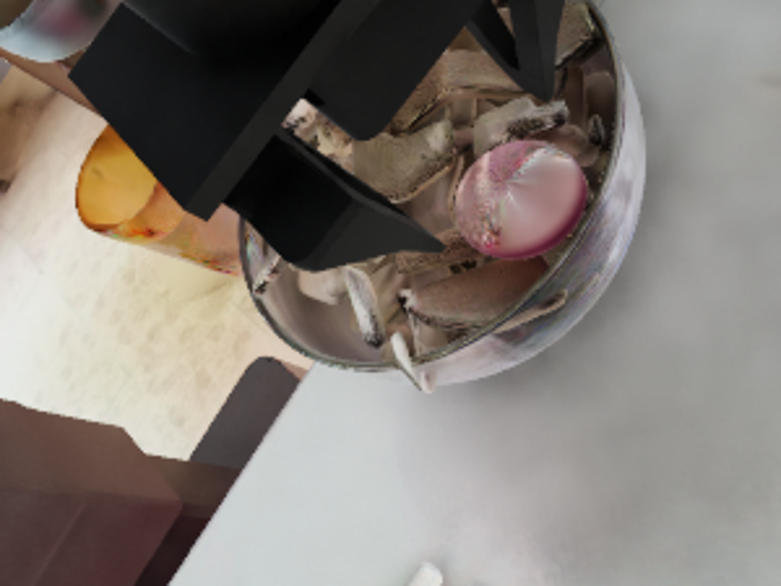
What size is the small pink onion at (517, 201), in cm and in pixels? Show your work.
Actual size ≈ 4.5 cm
Edges: (472, 247), (567, 152)
Size in pixels = √((567 − 472)² + (247 − 152)²) = 134 px
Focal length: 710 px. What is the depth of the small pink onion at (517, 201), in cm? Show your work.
Depth = focal length × actual size / size in pixels = 710 × 4.5 / 134 = 23.8 cm
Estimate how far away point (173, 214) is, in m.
1.341
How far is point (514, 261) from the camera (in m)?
0.257
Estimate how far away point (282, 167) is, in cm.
16.2
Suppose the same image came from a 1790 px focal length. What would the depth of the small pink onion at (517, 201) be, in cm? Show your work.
Depth = focal length × actual size / size in pixels = 1790 × 4.5 / 134 = 60.1 cm
